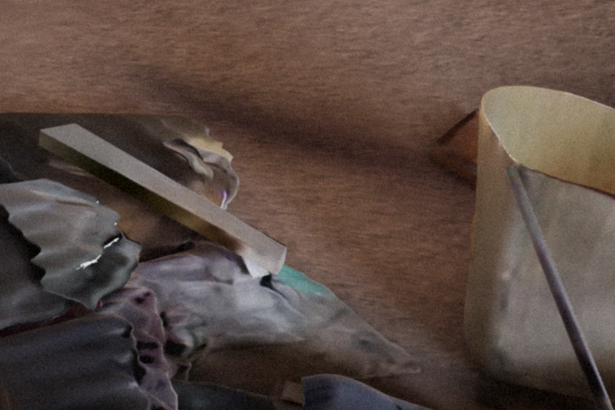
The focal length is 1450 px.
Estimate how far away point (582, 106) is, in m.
1.452
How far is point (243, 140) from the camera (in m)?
1.777
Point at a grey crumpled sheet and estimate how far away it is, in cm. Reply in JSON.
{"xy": [58, 212], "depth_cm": 131.7}
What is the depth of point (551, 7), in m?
2.238
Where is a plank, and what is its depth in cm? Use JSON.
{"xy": [235, 237], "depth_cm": 138.2}
